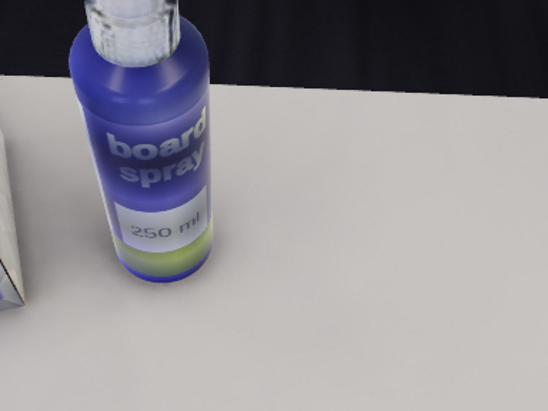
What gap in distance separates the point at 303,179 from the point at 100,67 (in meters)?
0.174

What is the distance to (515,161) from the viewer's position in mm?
408

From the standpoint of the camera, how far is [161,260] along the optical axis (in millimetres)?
329

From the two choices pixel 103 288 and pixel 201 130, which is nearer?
pixel 201 130

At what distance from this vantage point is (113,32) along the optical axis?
0.225 meters

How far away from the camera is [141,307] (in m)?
0.343

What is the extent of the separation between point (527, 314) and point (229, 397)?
0.156 meters

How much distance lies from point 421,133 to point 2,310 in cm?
25.0

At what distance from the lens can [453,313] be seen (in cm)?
35.2

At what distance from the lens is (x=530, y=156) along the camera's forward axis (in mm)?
411

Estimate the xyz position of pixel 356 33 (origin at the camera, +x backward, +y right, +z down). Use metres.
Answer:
(-1.547, 0.181, -0.379)

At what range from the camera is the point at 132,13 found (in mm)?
223

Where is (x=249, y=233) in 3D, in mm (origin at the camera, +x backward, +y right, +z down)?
(-371, -13, 15)

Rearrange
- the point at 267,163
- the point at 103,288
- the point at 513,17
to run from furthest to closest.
the point at 513,17
the point at 267,163
the point at 103,288

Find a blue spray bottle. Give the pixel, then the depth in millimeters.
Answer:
(154, 120), 246 millimeters

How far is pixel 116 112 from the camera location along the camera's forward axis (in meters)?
0.242

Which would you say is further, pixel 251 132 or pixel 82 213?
pixel 251 132

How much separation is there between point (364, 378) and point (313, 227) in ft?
0.282
